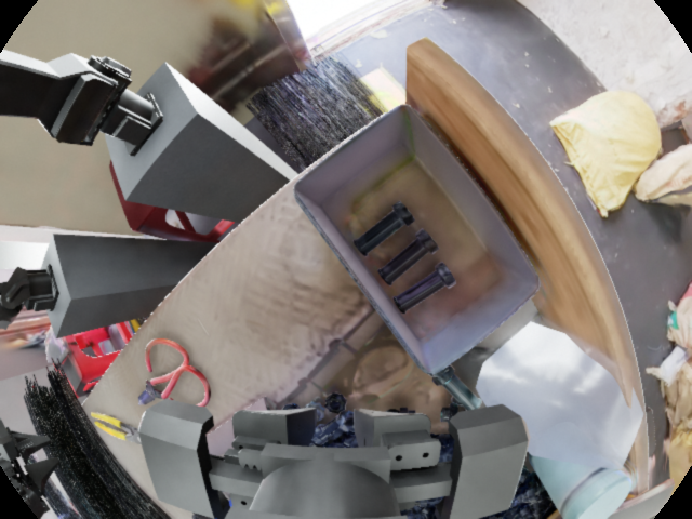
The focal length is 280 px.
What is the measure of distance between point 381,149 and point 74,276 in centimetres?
51.5

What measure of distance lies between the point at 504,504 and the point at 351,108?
43.60 inches

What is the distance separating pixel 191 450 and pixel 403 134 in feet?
0.753

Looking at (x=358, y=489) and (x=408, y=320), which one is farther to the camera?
(x=408, y=320)

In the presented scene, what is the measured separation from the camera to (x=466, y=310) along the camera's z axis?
0.198 meters

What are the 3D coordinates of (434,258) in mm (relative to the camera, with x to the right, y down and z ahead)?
(68, 0, 206)

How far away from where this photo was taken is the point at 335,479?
70 mm

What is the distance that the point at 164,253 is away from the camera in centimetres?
59.3

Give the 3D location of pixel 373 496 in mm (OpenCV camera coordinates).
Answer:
(9, 76, 65)

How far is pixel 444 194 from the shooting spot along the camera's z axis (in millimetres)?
201

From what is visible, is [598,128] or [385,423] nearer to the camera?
[385,423]

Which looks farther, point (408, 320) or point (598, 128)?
point (598, 128)

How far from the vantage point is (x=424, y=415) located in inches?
4.59

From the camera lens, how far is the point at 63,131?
128 mm

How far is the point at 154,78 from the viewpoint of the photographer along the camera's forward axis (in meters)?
0.253

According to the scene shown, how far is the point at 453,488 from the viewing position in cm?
8.5

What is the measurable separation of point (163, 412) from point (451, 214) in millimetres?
225
